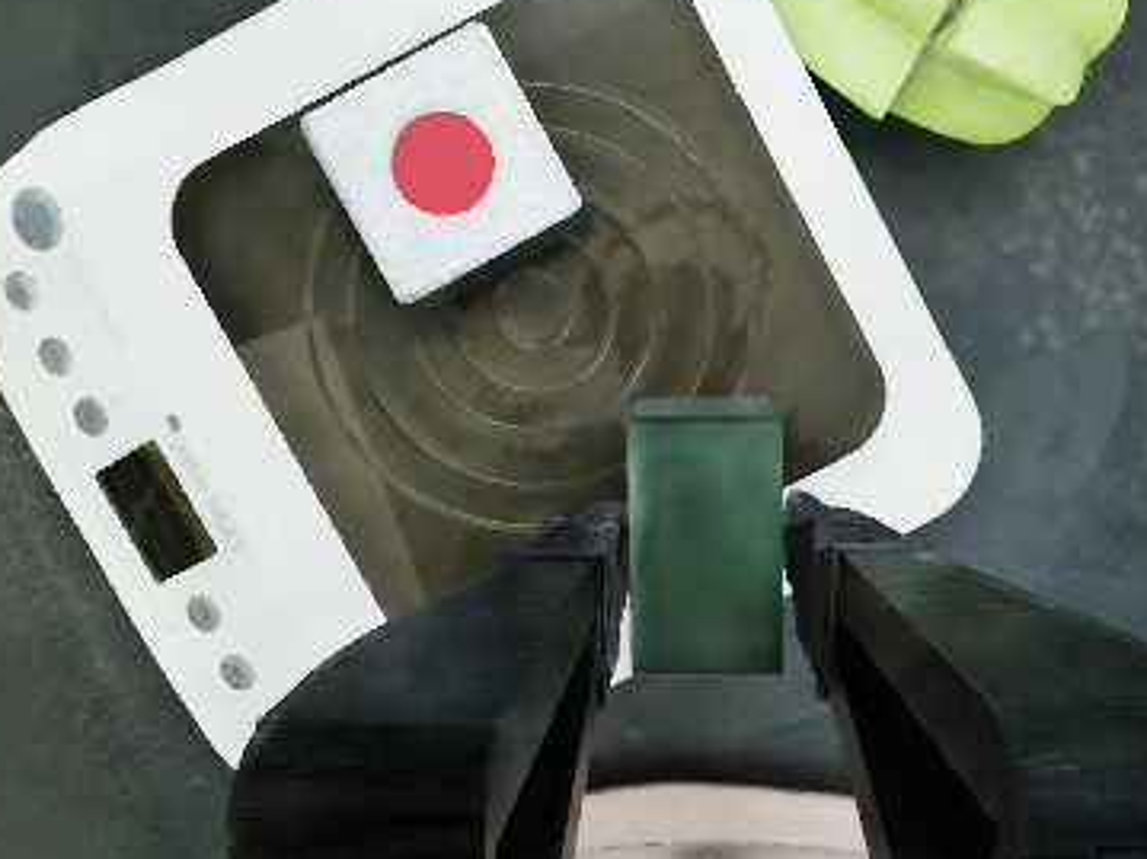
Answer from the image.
Operator: is the block at 413,135 thinner than 0.66 inches across
Robot: no
Operator: Find the distance between the green block at 678,605 and the camera. In inches, please. Tell me briefly.
Robot: Looks like 5.2 inches.
Operator: Camera-to-block at 413,135 range? In inches, please. Tell me briefly.
Robot: I'd say 6.4 inches.
Operator: How long is the green block at 678,605 please? In inches, please. Tell me briefly.
Robot: 1.7 inches.
Operator: How wide do my fingers need to spread to hold the green block at 678,605? In inches, please. Tell me briefly.
Robot: Probably around 0.8 inches.
